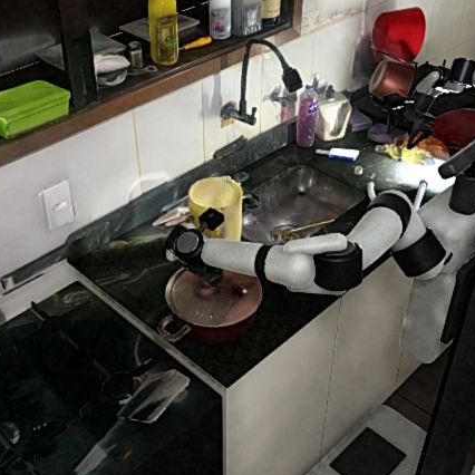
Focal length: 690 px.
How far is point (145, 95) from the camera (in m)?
1.800
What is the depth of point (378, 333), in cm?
211.4
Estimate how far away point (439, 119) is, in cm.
232.6
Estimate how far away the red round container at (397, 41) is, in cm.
220.3
